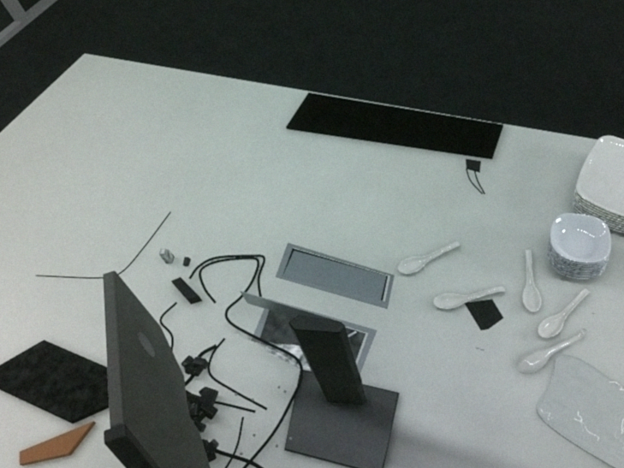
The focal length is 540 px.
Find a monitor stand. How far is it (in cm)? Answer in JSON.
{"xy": [331, 433], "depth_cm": 107.1}
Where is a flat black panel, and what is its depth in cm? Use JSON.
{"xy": [368, 125], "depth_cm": 159.5}
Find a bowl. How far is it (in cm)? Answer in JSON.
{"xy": [573, 232], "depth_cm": 121.9}
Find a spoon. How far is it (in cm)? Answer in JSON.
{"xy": [529, 299], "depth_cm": 120.6}
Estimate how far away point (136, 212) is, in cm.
150.9
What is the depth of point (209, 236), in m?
1.427
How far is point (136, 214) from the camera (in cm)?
150.5
